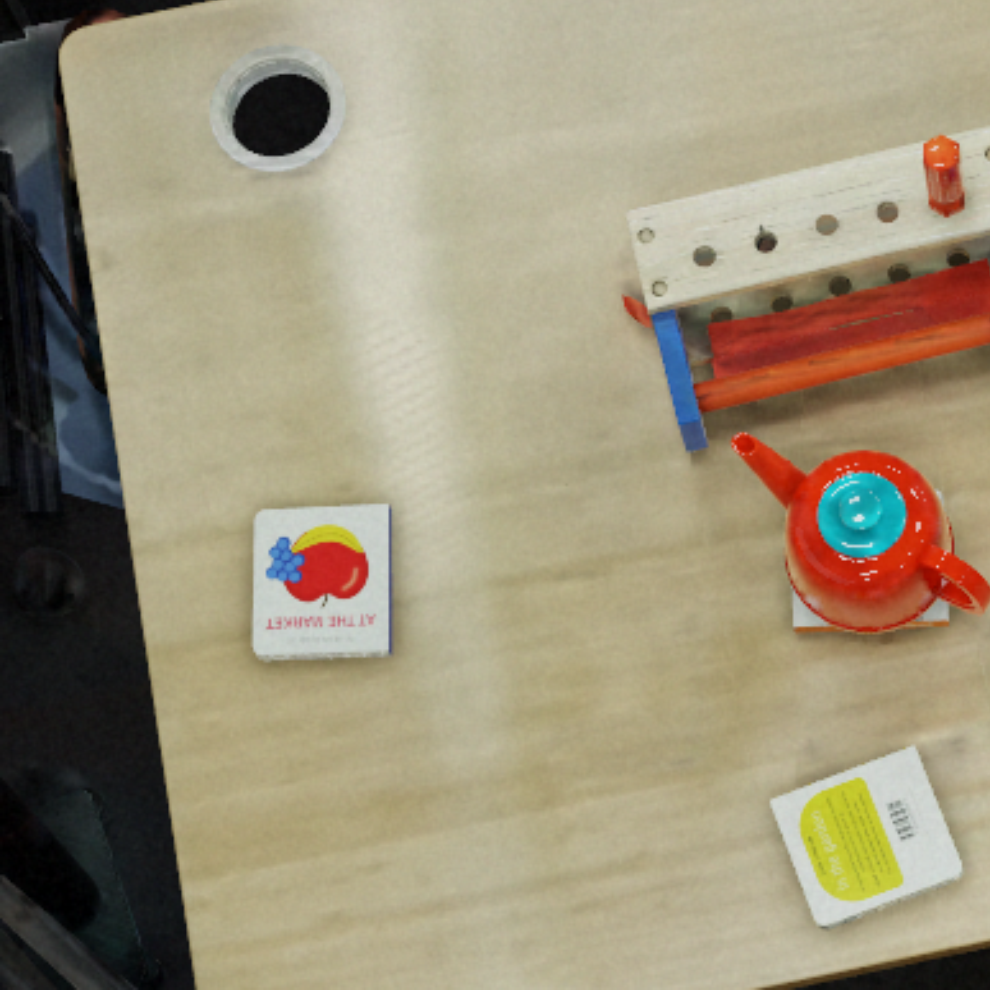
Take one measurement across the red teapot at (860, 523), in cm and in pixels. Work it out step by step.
Actual size ~ 11.3 cm
Edges: (785, 568), (930, 483)
Size in the image = sqrt((930 - 785)**2 + (568 - 483)**2) = 168 px
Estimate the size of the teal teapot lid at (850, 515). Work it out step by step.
Actual size ~ 5.6 cm
Edges: (816, 515), (904, 515)
Size in the image = 904 - 816 = 88 px
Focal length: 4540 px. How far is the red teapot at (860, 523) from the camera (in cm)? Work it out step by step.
Depth = focal length * actual size / size in the image = 4540 * 11.3 / 168 = 305.4 cm
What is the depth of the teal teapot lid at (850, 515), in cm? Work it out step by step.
Depth = focal length * actual size / size in the image = 4540 * 5.6 / 88 = 288.9 cm
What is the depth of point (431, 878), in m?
2.900
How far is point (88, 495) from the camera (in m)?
3.973
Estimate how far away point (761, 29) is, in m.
3.086
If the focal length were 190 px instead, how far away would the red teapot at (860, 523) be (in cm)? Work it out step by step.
Depth = focal length * actual size / size in the image = 190 * 11.3 / 168 = 12.8 cm
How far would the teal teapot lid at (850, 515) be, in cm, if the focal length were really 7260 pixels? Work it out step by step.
Depth = focal length * actual size / size in the image = 7260 * 5.6 / 88 = 462.0 cm
